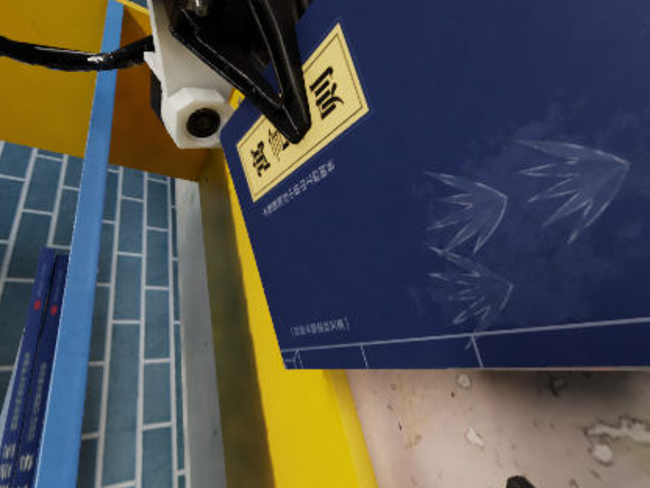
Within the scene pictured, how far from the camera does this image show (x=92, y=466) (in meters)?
0.479

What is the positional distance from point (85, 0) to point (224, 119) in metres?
0.262

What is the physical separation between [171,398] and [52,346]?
40.2cm

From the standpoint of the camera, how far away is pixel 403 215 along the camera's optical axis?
117 mm

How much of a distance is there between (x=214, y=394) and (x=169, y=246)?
1.185 ft

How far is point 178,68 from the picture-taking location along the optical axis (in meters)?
0.213

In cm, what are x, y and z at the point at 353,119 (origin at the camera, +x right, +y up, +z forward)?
(1.1, 4.2, 12.7)

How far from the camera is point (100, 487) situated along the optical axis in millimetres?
471

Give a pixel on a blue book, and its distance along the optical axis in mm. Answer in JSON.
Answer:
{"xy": [463, 222], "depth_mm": 100}

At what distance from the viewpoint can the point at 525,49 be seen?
0.080m

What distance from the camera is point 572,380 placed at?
12.2 centimetres

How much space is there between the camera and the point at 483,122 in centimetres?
9.1

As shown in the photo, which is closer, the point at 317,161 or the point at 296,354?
the point at 317,161

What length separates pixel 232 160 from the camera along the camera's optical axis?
204mm

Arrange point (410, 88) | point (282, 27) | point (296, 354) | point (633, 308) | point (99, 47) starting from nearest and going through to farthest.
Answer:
point (633, 308)
point (410, 88)
point (282, 27)
point (296, 354)
point (99, 47)

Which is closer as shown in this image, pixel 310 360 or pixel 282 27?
pixel 282 27

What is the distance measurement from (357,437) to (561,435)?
0.117m

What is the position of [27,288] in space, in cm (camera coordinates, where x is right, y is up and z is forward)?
(-39.9, -6.2, 56.8)
